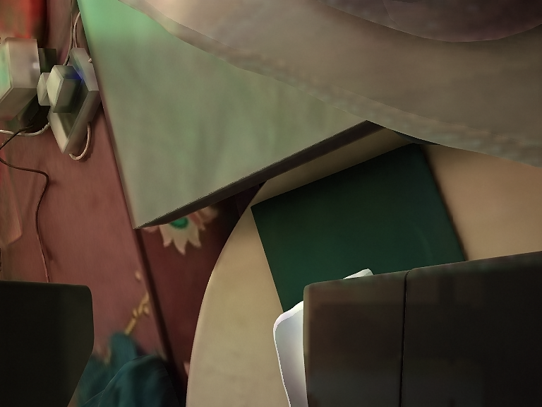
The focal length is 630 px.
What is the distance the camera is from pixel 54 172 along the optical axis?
107.4 cm

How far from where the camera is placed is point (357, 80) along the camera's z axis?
0.467ft

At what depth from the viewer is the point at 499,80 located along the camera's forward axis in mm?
125

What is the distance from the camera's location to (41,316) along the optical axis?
0.079m

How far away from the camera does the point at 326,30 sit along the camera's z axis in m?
0.139

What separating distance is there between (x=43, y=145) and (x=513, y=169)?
2.937 ft

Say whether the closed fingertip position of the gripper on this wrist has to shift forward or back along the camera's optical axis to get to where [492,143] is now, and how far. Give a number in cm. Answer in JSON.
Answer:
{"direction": "forward", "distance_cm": 3.6}

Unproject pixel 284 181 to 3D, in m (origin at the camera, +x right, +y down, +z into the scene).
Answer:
(0.012, -0.020, 0.563)

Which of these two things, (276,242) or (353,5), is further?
(276,242)

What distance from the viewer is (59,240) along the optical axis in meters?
1.099

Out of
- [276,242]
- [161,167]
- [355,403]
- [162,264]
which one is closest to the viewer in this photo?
[355,403]

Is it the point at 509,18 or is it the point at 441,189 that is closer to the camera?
the point at 509,18

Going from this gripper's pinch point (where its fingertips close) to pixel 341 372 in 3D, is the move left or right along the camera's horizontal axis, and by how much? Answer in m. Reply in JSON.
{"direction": "right", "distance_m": 0.019}

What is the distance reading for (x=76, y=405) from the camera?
1149 millimetres

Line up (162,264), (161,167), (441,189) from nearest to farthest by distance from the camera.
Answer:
1. (441,189)
2. (161,167)
3. (162,264)

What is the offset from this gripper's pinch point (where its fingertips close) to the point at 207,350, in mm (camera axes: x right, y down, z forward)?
(-58, 144, 589)

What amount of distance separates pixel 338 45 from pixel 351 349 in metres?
0.092

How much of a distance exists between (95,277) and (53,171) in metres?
0.211

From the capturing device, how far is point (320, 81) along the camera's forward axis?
0.485 ft

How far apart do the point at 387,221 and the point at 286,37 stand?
1.116ft

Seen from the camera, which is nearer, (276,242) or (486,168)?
(486,168)

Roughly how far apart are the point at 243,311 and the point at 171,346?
257 millimetres

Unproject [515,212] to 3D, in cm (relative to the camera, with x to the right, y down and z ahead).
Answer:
(15.7, 0.6, 40.3)

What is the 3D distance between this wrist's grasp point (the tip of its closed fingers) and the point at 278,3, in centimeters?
7.7

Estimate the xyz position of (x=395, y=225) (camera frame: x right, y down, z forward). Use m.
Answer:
(0.093, 0.016, 0.466)

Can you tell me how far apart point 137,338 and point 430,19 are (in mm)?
882

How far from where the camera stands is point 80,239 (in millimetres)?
1030
